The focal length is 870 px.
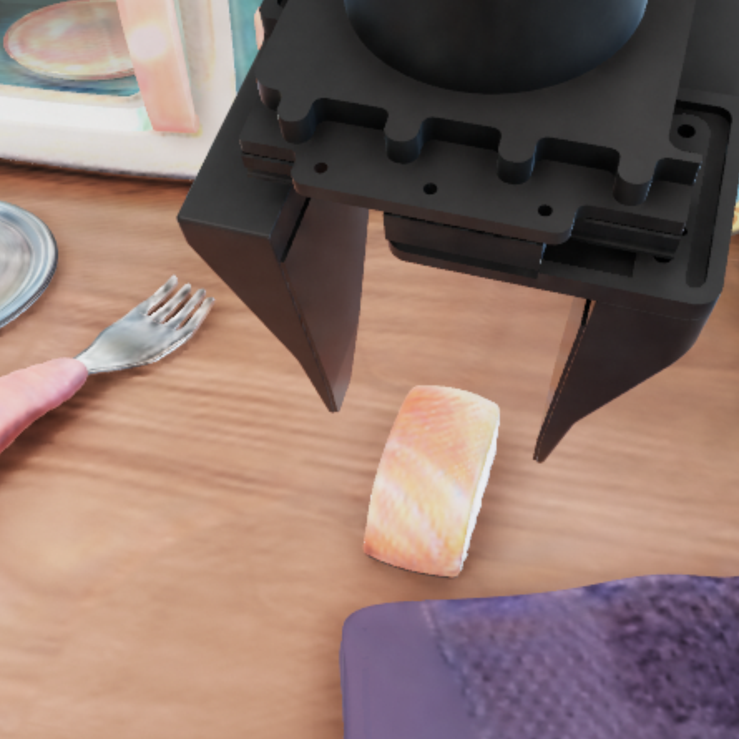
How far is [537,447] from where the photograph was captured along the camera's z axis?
219 millimetres

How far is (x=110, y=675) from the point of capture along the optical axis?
214 mm

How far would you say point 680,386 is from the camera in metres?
0.291

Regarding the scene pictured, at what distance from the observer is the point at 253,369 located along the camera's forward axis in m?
0.293

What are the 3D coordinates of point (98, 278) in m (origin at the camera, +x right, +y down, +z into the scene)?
(-0.100, -0.034, 0.326)

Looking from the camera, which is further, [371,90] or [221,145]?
[221,145]

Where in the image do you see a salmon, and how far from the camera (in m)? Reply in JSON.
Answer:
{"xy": [452, 459], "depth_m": 0.228}

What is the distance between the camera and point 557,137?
0.483ft

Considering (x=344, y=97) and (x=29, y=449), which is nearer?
(x=344, y=97)

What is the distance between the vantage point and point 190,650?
0.219m

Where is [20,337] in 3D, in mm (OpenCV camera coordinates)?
(-119, -11, 301)

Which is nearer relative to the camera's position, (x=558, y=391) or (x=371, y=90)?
(x=371, y=90)

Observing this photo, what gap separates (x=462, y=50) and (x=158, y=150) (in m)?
0.242

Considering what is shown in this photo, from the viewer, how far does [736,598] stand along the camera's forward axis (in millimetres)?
220

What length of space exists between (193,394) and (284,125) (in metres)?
0.145

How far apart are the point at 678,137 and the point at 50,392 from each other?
190 millimetres

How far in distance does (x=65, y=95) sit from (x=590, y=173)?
10.77 inches

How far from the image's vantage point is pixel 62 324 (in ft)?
1.007
